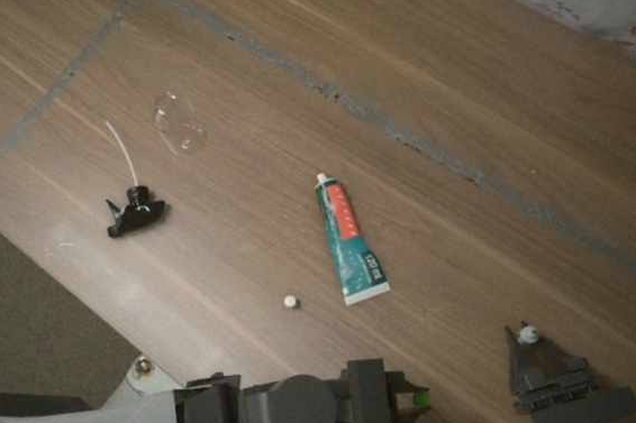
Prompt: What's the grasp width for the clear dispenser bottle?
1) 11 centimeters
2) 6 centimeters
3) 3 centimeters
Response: 2) 6 centimeters

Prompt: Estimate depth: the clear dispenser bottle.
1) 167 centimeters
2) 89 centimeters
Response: 2) 89 centimeters

